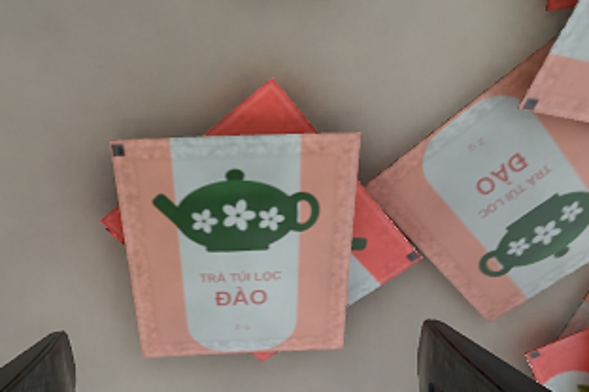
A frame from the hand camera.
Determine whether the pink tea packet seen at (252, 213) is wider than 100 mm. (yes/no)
No.

